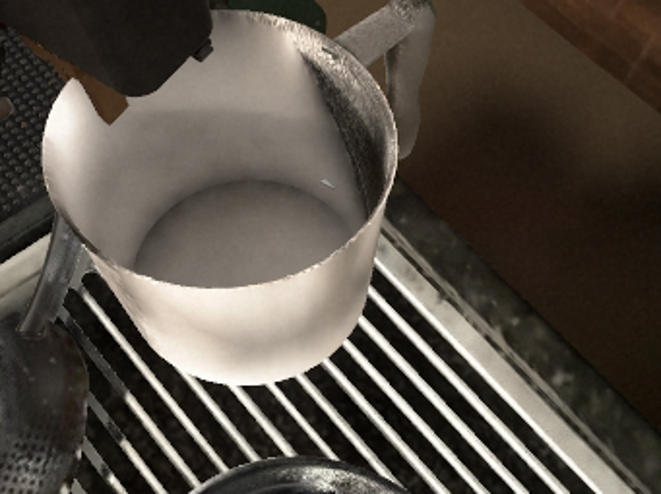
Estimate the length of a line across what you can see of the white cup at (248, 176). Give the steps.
Actual span ≈ 18.3 cm
Endpoints: (230, 9), (271, 383)
Apparent span = sqrt((271 - 230)^2 + (383 - 9)^2) = 376 px
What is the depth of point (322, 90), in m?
0.321
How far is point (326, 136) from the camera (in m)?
0.350
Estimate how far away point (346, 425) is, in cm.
37.6
